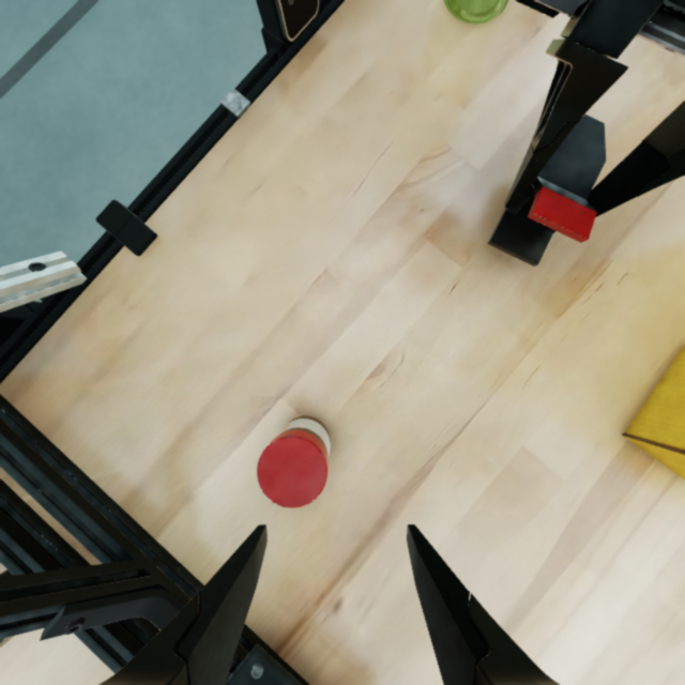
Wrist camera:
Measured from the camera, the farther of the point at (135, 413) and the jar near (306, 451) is the point at (135, 413).
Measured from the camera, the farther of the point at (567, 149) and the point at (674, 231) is the point at (674, 231).
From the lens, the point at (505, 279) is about 20.3 centimetres away.
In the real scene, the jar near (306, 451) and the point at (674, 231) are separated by 36.4 centimetres, point to point.
